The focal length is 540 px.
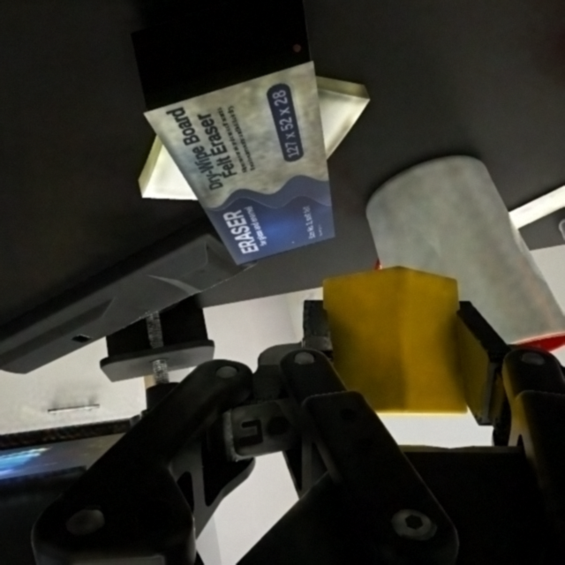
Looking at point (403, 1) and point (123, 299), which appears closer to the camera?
point (403, 1)

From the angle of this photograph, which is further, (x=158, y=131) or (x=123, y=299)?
(x=123, y=299)

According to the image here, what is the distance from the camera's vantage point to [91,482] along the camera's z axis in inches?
3.44

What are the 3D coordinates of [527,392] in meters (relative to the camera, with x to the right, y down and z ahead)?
(0.048, 0.021, 0.105)

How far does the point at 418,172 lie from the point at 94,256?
18.7cm

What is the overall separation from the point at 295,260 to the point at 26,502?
4.489 feet

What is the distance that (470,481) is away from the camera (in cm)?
9.1

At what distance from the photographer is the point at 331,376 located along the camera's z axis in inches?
4.65

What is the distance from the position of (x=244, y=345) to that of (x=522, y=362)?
76.49 inches

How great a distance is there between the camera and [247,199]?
0.704ft

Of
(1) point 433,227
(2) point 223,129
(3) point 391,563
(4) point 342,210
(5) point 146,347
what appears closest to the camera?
(3) point 391,563

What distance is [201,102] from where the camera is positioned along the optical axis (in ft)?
0.52

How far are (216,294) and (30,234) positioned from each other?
6.32 inches

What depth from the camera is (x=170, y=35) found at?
0.16 m

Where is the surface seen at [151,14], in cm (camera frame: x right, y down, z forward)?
(-4.1, -8.4, 16.9)

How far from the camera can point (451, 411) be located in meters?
0.15

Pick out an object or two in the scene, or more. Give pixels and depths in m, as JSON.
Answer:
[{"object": "eraser box", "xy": [216, 123], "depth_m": 0.167}, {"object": "dark slab", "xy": [109, 309], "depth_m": 0.329}]

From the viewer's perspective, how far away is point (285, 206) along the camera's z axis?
0.23 meters
